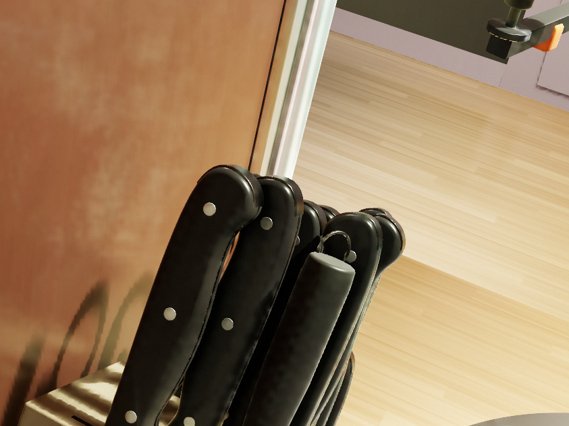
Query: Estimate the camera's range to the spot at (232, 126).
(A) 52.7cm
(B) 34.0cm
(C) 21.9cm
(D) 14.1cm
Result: (A)
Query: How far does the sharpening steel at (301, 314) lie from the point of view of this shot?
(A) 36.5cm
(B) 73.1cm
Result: (A)
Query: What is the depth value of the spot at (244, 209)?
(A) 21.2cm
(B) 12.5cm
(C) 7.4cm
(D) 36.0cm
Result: (D)
